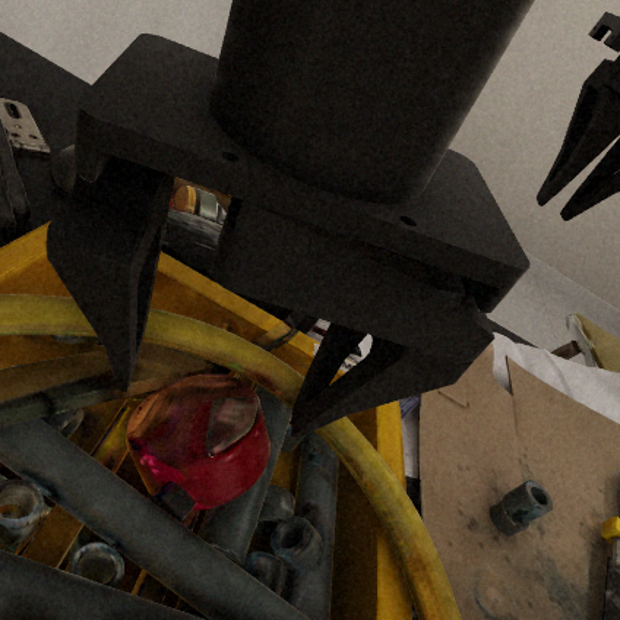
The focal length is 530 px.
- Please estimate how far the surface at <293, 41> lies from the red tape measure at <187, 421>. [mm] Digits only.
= 130
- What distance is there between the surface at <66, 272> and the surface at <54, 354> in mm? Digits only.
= 128
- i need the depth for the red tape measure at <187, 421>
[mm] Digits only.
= 189
